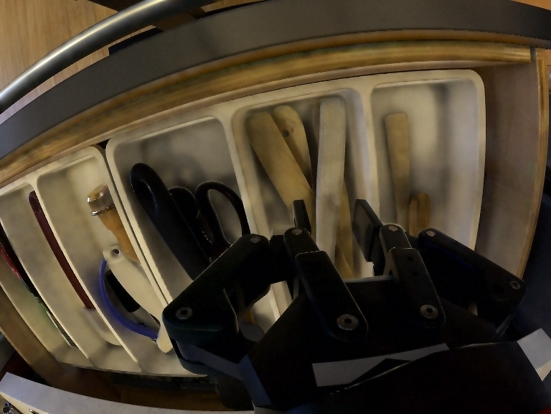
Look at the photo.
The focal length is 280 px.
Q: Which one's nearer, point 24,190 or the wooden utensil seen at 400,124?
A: The nearer one is the wooden utensil seen at 400,124.
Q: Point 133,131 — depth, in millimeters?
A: It's about 175 mm away.
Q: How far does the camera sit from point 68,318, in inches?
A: 11.0 in from the camera.
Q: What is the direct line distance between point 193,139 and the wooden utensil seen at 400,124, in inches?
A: Just about 6.7 in.
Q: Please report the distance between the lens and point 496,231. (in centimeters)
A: Roughly 20.4 cm from the viewpoint.
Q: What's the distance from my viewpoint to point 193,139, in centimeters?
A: Roughly 22.0 cm from the viewpoint.
